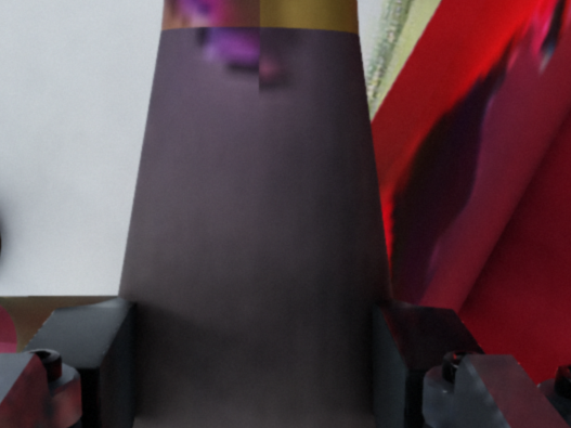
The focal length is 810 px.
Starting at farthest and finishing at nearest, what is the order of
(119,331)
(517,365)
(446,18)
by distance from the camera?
(446,18) > (119,331) > (517,365)

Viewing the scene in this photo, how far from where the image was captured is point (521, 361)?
13.70 inches

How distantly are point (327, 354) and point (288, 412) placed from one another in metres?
0.011

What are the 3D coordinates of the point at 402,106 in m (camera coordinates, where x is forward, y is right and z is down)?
(0.228, 0.033, -0.030)

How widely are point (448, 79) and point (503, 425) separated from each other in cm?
17.0

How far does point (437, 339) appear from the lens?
0.388ft

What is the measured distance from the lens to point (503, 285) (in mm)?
355

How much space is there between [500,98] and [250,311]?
176 millimetres

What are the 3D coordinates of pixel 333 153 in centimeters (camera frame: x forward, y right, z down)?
(13.5, 0.8, -1.0)

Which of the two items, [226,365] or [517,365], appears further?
[226,365]

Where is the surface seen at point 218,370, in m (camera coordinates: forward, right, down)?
(0.131, -0.011, 0.025)

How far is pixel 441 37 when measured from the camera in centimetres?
23.0

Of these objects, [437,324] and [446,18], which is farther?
[446,18]

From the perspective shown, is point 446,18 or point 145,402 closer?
point 145,402

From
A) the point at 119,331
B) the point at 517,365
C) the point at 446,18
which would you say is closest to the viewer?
the point at 517,365

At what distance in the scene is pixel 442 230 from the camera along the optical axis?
0.288m

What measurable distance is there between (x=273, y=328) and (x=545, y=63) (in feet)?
0.695

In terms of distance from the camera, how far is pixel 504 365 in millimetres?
87

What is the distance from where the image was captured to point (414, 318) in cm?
12.8

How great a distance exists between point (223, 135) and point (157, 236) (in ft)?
0.069

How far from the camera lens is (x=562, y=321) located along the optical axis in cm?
34.6

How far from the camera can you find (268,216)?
131mm
